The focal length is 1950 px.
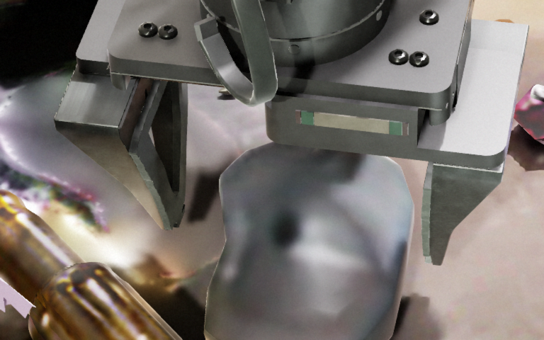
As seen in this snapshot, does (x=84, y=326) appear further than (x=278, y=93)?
Yes

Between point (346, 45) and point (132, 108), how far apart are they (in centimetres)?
7.6

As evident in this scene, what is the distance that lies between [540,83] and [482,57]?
137 mm

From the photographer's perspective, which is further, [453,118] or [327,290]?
[327,290]

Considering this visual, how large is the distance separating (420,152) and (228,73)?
0.204 feet

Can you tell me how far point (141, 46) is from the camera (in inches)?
22.57

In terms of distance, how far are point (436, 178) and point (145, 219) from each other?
146 mm

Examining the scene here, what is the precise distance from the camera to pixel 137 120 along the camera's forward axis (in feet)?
1.990

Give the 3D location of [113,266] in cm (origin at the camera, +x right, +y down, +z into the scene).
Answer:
(-5.4, 3.3, 67.2)

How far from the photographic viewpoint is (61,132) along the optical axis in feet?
1.950

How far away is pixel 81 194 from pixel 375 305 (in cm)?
12.9

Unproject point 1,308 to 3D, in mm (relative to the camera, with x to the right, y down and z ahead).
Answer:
(-52, 26, 371)

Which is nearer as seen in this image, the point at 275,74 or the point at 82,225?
the point at 275,74

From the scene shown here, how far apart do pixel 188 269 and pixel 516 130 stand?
0.134 metres

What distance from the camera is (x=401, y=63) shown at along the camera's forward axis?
0.563 metres

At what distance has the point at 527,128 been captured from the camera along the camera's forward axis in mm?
695

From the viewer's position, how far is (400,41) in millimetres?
570

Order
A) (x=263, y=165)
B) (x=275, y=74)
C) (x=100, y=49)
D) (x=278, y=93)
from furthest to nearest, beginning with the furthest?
(x=263, y=165) → (x=100, y=49) → (x=278, y=93) → (x=275, y=74)

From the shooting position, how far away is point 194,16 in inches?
22.91

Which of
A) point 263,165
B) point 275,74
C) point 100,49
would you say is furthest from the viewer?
point 263,165

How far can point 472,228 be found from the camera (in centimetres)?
67.8

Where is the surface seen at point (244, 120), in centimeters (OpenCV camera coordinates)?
(-1.0, -1.8, 72.0)

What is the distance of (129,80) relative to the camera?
0.581 meters
